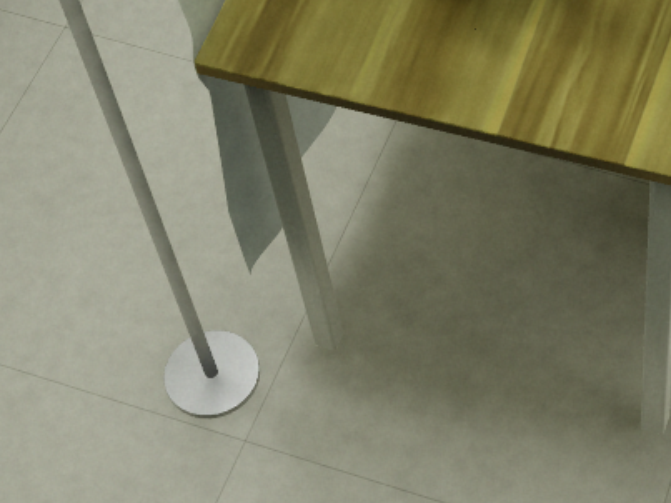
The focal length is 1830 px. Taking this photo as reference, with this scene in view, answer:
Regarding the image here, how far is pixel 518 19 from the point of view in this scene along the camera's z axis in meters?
2.094

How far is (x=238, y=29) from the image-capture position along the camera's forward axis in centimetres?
213.4

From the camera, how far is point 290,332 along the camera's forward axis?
9.090 ft

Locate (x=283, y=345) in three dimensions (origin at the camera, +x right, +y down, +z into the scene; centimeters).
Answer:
(-7.5, 13.9, 276.0)

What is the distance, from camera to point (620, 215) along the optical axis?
280.4cm

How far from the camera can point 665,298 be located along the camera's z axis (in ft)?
7.462

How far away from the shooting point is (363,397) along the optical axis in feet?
8.855

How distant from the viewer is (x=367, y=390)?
8.871 ft

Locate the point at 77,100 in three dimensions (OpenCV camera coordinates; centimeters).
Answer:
(-41.7, -24.7, 304.5)

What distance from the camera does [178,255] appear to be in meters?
2.865

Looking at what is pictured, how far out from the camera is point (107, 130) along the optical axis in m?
3.006
